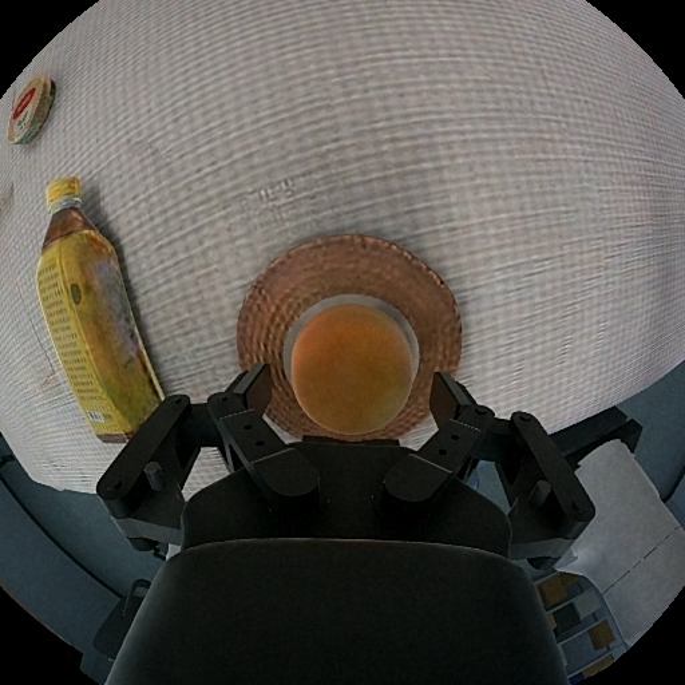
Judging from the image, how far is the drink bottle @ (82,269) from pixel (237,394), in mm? They're about 146 millimetres apart.
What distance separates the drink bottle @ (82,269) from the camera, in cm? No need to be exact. 13 centimetres.
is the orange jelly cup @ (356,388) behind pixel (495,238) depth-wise no
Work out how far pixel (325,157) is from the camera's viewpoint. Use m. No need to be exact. Looks like 0.15 metres.
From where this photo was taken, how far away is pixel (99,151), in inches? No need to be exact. It's roughly 5 inches from the lens.
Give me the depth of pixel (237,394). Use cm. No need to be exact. Estimated at 11 centimetres.
